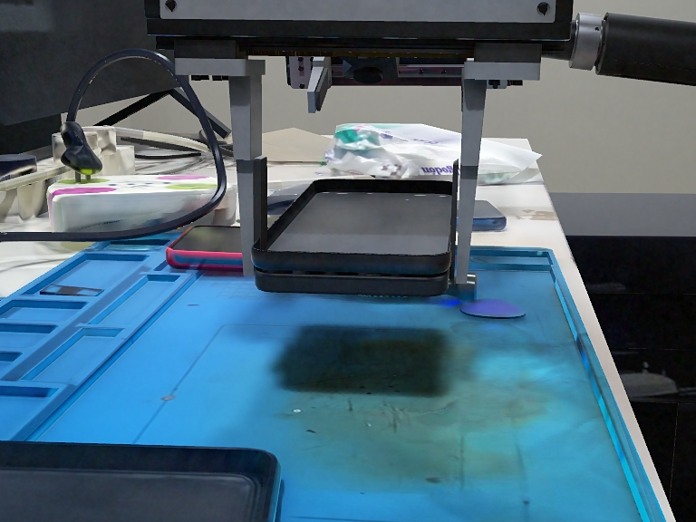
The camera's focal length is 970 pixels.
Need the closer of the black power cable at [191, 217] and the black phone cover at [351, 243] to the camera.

The black phone cover

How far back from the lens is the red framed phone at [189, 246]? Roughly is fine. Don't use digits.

Sixty centimetres

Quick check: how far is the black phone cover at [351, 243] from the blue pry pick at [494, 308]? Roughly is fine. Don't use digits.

Fourteen centimetres

